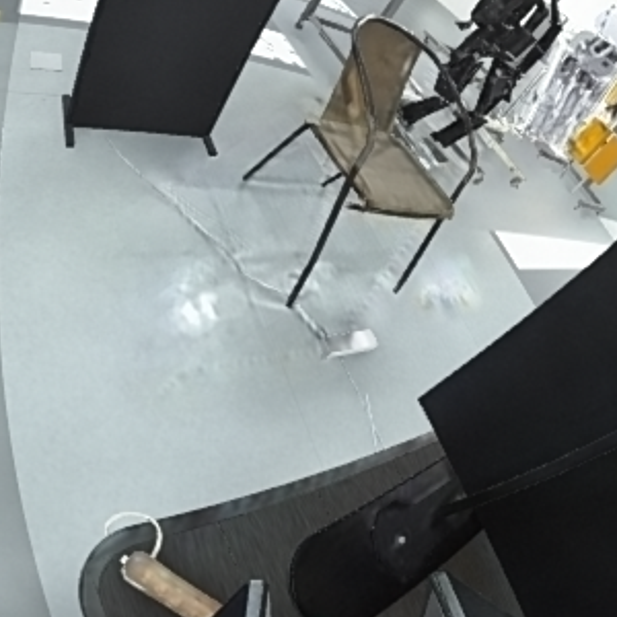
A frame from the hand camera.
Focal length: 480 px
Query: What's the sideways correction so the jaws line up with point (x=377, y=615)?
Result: Right 1.8 inches.
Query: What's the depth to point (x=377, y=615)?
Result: 11.0 inches.
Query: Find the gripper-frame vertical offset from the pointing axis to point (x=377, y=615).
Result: Down 6.5 inches.
